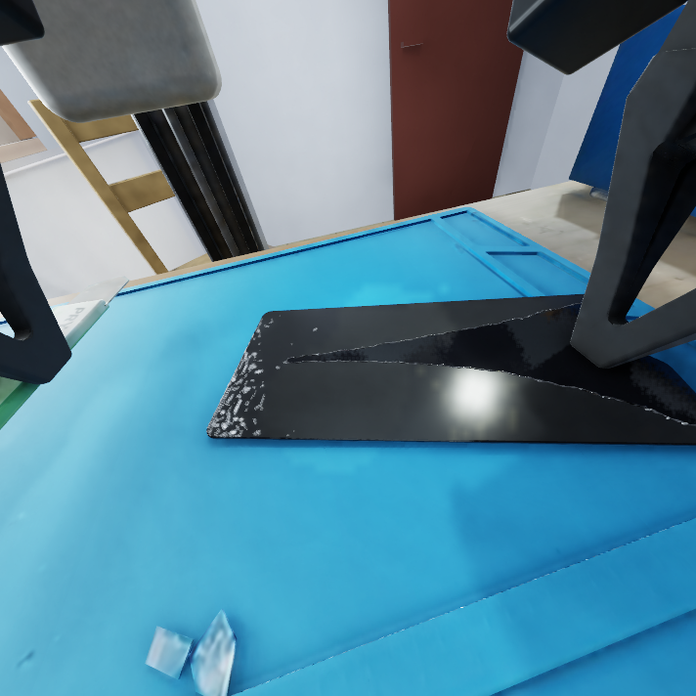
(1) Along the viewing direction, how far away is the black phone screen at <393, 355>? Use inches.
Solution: 4 inches.
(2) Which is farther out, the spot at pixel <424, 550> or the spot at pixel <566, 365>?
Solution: The spot at pixel <566, 365>.
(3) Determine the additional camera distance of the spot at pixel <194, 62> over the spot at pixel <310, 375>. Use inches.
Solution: 6 inches.
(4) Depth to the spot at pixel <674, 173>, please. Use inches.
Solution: 3 inches.
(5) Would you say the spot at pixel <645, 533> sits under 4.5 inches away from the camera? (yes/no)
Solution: Yes.
